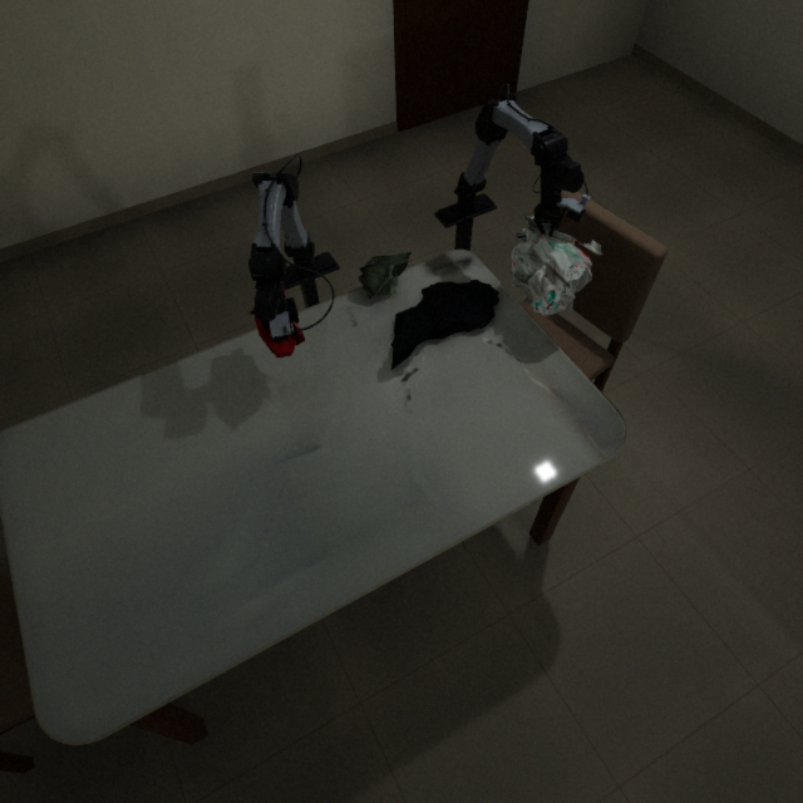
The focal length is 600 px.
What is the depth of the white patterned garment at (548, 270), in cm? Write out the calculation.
Real size ~ 23.9 cm
Endpoints: (512, 249), (579, 289)
Size in the image = sqrt((579 - 512)**2 + (289 - 249)**2) = 78 px
Distance = focal length * real size / size in the image = 600 * 23.9 / 78 = 183.8 cm
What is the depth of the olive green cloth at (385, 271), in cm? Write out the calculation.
Real size ~ 12.3 cm
Endpoints: (383, 255), (388, 294)
Size in the image = sqrt((388 - 383)**2 + (294 - 255)**2) = 39 px
Distance = focal length * real size / size in the image = 600 * 12.3 / 39 = 189.2 cm
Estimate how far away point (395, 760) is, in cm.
190.2
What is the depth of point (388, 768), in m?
1.89
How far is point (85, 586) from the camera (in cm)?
144.5
